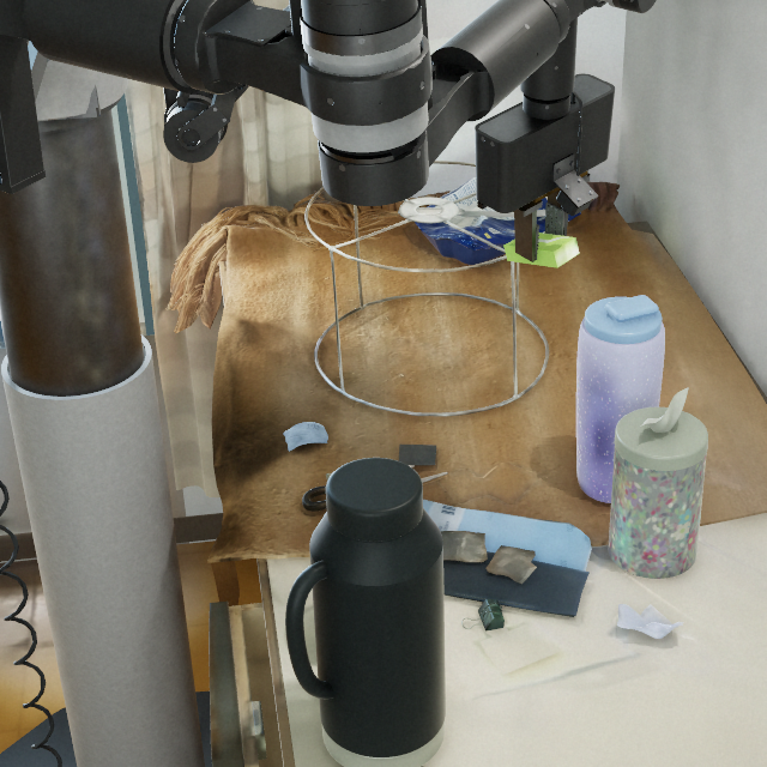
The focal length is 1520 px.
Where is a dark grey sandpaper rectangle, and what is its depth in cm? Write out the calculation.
Location: (414, 458)
Edges: (399, 454), (435, 454)
Size in the image = 435 - 399 = 36 px
Actual size ≈ 4.4 cm
Distance from the camera = focal length × actual size / size in the image = 1520 × 4.4 / 36 = 185.8 cm
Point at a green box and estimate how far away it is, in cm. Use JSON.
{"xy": [561, 251], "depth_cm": 142.9}
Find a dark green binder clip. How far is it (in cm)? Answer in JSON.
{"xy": [489, 614], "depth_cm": 157.5}
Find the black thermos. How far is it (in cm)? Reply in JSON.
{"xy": [387, 587], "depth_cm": 128.7}
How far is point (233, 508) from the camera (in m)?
1.769
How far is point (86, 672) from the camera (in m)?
1.987
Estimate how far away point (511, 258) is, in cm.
147.5
